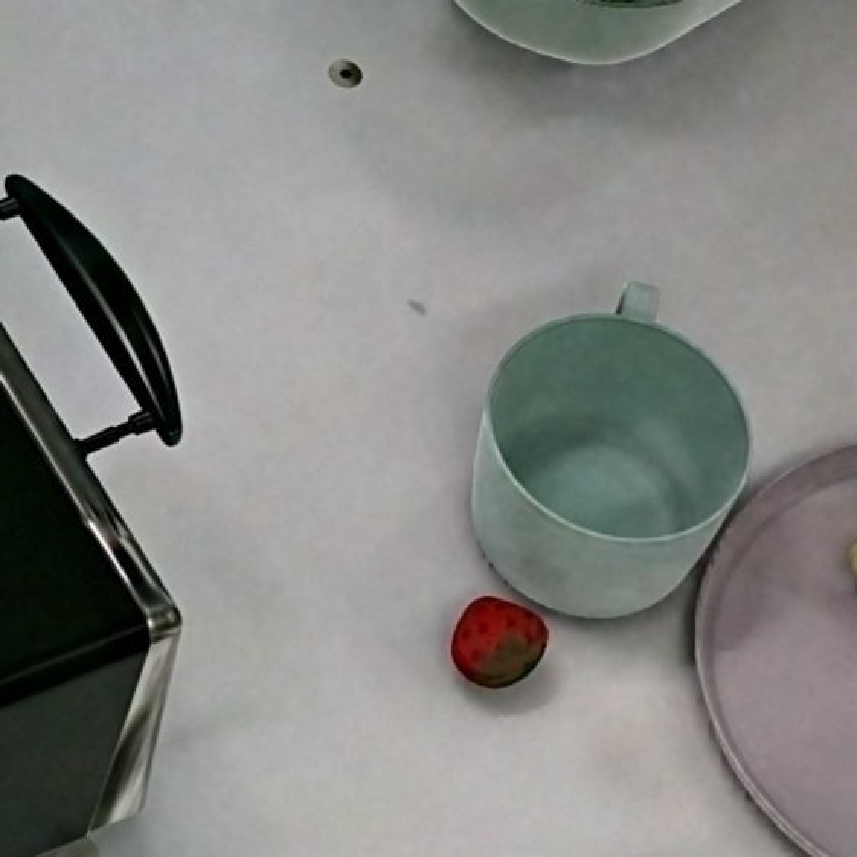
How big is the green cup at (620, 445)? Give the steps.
True size ≈ 14.1 cm
Edge pixels: (485, 553), (721, 366)
Apparent size = √((721 − 485)² + (553 − 366)²) = 301 px
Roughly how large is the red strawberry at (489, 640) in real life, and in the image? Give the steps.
True size ≈ 4.2 cm
Edge pixels: (457, 624), (538, 664)
Apparent size = √((538 − 457)² + (664 − 624)²) = 90 px
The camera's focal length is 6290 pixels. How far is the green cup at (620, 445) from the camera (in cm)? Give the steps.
Depth = focal length × true size ÷ apparent size = 6290 × 14.1 ÷ 301 = 294.6 cm
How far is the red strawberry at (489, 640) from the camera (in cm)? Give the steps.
Depth = focal length × true size ÷ apparent size = 6290 × 4.2 ÷ 90 = 293.5 cm
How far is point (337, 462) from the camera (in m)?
2.956
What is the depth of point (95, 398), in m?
2.941
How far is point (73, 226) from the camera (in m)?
2.748
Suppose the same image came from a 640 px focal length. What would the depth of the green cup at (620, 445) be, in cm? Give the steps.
Depth = focal length × true size ÷ apparent size = 640 × 14.1 ÷ 301 = 30.0 cm
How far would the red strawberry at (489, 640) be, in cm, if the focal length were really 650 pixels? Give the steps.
Depth = focal length × true size ÷ apparent size = 650 × 4.2 ÷ 90 = 30.3 cm
